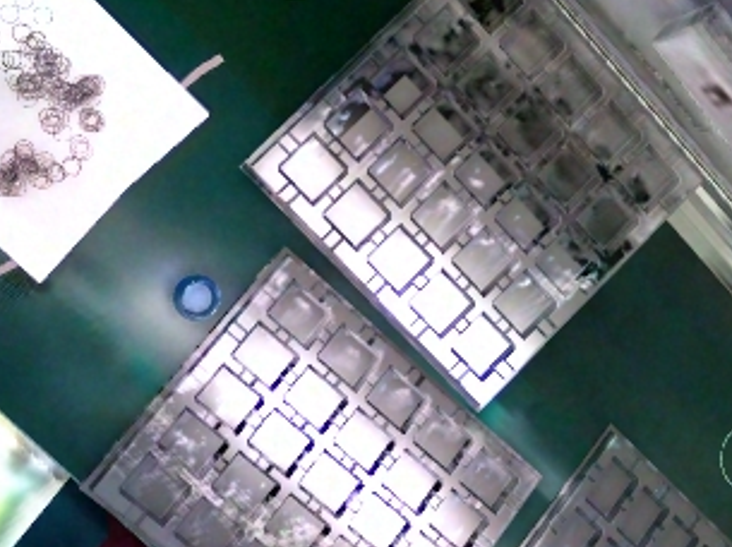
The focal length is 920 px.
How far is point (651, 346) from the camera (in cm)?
104.2
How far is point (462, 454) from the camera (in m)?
0.945
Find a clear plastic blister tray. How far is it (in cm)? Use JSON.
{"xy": [226, 464], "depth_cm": 87.3}
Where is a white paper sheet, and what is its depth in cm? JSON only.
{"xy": [54, 226], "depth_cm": 85.6}
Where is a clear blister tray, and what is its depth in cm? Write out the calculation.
Position in the image: (471, 205)
Endpoints: (362, 47), (597, 289)
Apparent size = sqrt((597 - 362)^2 + (289 - 47)^2) = 337 px
True size ≈ 35.0 cm
Distance = focal length * true size / apparent size = 920 * 35.0 / 337 = 95.5 cm
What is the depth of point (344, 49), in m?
0.952
